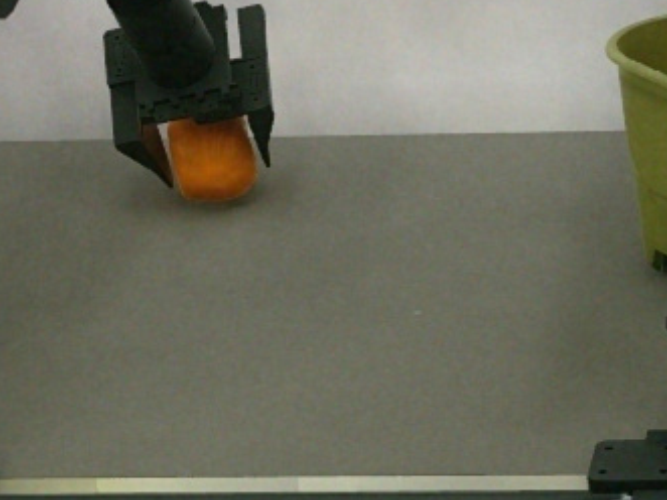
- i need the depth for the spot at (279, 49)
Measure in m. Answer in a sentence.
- The z-distance from the camera to the spot at (279, 49) is 3.98 m.
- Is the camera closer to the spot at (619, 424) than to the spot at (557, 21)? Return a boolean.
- true
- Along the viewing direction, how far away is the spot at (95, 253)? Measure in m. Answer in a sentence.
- The photo places the spot at (95, 253) at a depth of 3.78 m.
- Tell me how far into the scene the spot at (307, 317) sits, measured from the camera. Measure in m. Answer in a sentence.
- From the lens, the spot at (307, 317) is about 3.61 m away.
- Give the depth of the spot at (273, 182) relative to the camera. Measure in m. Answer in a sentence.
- Seen from the camera, the spot at (273, 182) lies at a depth of 3.90 m.
